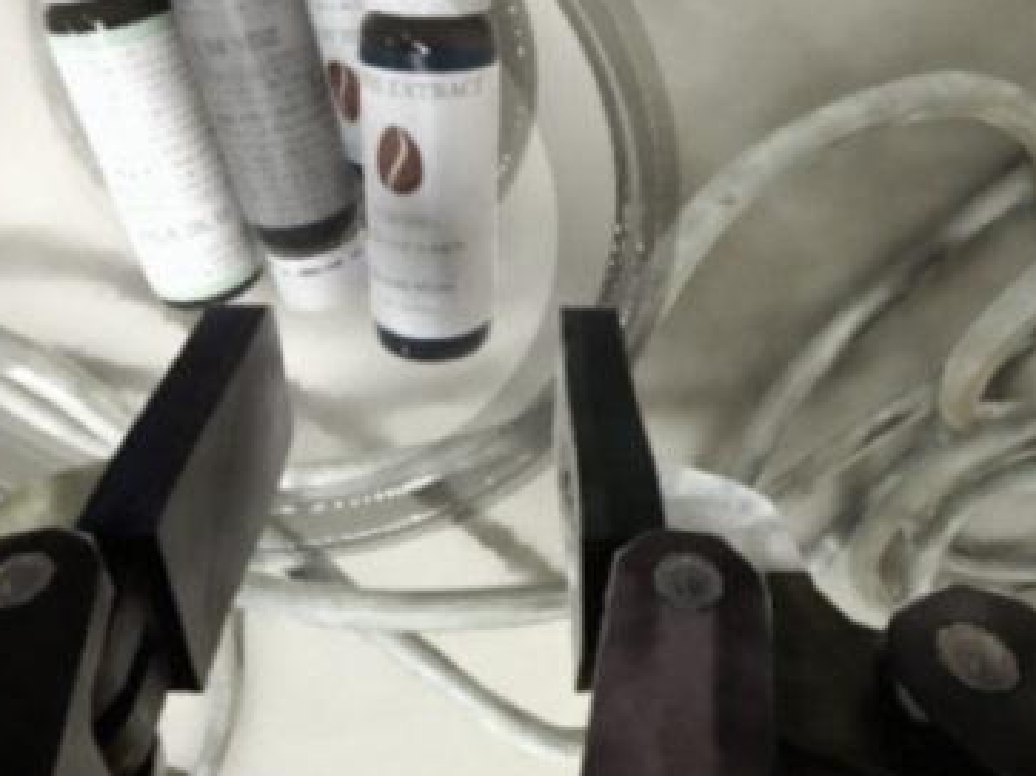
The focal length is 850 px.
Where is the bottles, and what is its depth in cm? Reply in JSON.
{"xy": [266, 146], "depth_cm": 16.1}
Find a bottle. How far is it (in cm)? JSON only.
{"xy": [418, 218], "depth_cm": 14.7}
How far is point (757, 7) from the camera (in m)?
0.187
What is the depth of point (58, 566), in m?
0.064
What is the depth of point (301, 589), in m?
0.183
